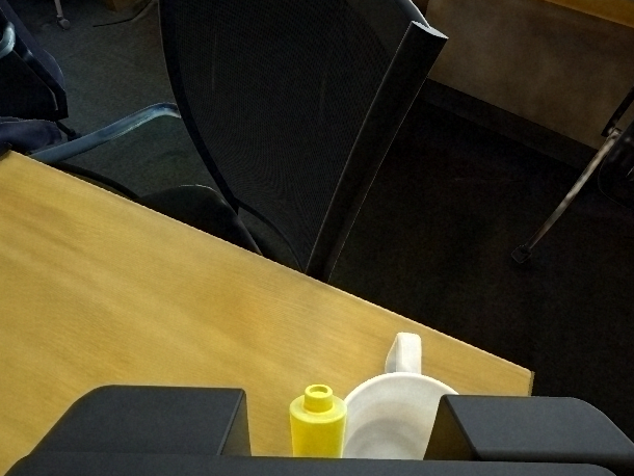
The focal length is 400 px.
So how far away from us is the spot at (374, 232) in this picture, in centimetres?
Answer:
132.7
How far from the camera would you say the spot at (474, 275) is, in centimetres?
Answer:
123.1
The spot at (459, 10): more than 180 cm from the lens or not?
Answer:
No
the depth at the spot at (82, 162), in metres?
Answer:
1.507
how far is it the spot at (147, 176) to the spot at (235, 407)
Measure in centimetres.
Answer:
157.0
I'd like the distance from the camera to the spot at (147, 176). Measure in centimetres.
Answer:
146.9
